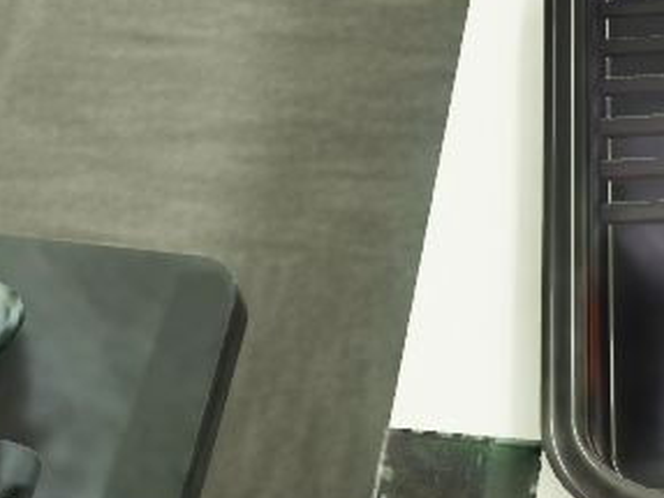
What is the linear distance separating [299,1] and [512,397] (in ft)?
3.710

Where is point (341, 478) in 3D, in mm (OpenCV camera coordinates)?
(8, 187, 1371)

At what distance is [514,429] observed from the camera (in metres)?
0.529

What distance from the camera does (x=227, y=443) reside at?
4.615 feet

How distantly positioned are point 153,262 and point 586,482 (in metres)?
0.219

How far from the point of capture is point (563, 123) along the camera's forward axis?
546 mm

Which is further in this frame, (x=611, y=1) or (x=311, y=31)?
(x=311, y=31)

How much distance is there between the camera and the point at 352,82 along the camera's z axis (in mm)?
1565

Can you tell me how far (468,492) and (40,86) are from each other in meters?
1.182

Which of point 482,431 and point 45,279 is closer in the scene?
point 482,431

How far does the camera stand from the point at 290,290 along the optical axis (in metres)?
1.468

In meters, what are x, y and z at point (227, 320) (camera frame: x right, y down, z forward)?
(-0.038, 0.026, 0.620)

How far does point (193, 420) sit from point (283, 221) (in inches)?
35.69

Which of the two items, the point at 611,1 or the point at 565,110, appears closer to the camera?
the point at 565,110

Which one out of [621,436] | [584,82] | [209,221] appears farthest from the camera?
[209,221]

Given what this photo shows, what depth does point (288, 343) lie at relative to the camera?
144.2 cm

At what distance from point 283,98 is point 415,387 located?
3.437ft

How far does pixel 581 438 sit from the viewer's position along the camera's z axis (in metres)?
0.491

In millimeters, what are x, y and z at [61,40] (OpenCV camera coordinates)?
(-265, -204, 1658)

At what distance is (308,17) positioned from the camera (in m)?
1.613

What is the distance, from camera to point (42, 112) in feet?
5.309

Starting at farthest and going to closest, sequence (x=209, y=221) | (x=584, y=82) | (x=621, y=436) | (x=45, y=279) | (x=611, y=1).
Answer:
(x=209, y=221) → (x=45, y=279) → (x=611, y=1) → (x=584, y=82) → (x=621, y=436)

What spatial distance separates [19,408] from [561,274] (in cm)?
21.6
